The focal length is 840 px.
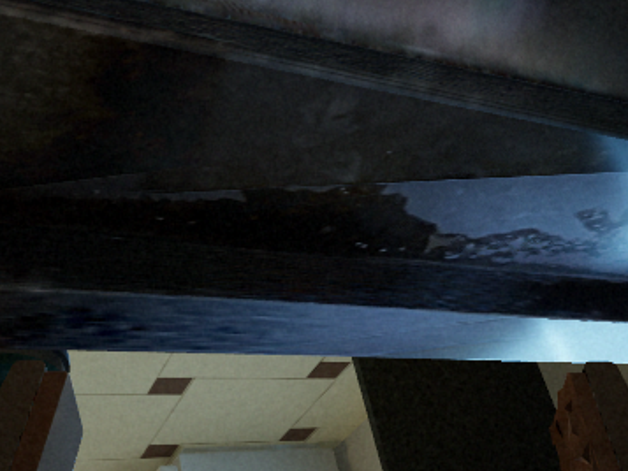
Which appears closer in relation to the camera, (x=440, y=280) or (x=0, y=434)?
(x=0, y=434)

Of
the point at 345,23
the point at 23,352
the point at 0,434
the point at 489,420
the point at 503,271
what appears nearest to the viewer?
the point at 0,434

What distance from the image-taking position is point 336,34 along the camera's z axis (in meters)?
0.250

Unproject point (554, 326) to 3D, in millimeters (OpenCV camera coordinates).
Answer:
(102, 38, 353)

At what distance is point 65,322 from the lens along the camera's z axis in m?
0.268

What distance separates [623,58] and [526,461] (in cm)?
176.6

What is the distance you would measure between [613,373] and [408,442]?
5.847 feet

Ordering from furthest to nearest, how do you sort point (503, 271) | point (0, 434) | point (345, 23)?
point (503, 271) → point (345, 23) → point (0, 434)

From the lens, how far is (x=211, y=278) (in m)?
0.281

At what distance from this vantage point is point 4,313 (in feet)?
0.841

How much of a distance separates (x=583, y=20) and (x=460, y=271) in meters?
0.107

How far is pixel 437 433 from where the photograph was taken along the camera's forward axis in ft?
6.154

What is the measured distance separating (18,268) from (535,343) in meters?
0.220

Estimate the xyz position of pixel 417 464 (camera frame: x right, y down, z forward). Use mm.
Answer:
(225, 498, 1799)

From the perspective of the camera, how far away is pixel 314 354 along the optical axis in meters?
0.325

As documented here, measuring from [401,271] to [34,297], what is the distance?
13.8 cm

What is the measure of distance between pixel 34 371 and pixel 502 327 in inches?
10.34

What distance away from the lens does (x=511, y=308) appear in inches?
13.31

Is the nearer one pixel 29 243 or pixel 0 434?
pixel 0 434

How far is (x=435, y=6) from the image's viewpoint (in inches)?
11.18

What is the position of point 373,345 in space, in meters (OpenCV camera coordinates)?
(0.024, 0.044, 0.330)

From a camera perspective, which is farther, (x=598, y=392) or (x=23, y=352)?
(x=23, y=352)

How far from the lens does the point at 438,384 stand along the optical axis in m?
1.968
